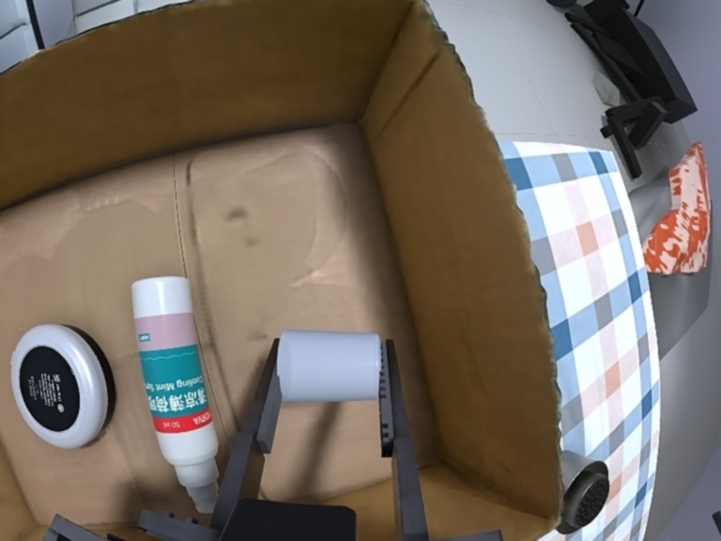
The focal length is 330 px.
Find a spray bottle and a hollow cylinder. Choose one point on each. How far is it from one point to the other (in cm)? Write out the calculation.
Spray bottle: at (169, 402), depth ≈ 13.8 cm
Hollow cylinder: at (356, 356), depth ≈ 13.6 cm
Gap in the image plane ≈ 9.7 cm
Depth gap = 13.8 - 13.6 = 0.2 cm
Distance = sqrt(gap in the image plane^2 + depth gap^2) = sqrt(9.7^2 + 0.2^2) = 9.7 cm
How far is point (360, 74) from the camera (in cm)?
17.5
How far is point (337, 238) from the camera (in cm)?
20.6
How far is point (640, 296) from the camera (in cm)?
29.6
